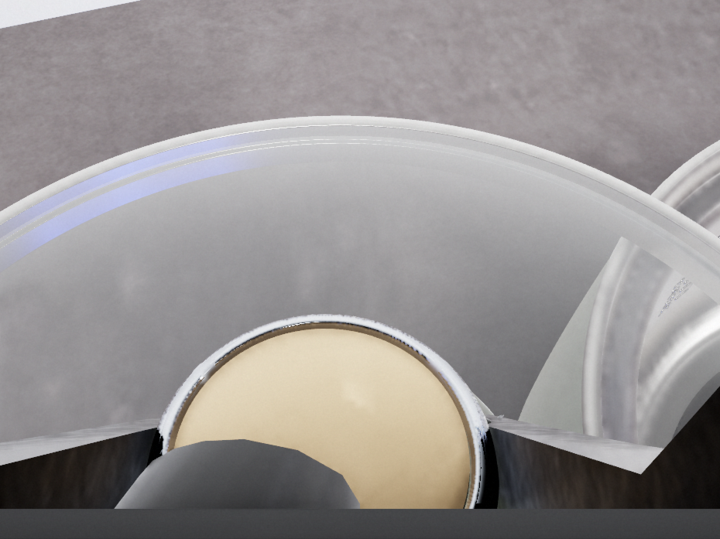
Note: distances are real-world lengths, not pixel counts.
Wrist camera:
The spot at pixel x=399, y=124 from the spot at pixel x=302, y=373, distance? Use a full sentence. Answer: The spot at pixel x=399, y=124 and the spot at pixel x=302, y=373 are 11.5 cm apart.
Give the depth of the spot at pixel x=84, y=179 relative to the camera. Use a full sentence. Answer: The camera sees the spot at pixel x=84, y=179 at a depth of 19.6 cm.
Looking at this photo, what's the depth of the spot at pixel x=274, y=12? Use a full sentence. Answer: From where the picture was taken, the spot at pixel x=274, y=12 is about 46.0 cm away.
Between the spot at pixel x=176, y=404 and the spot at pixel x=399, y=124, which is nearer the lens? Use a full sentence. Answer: Comparing the spot at pixel x=399, y=124 and the spot at pixel x=176, y=404, the smaller distance from the camera belongs to the spot at pixel x=176, y=404.
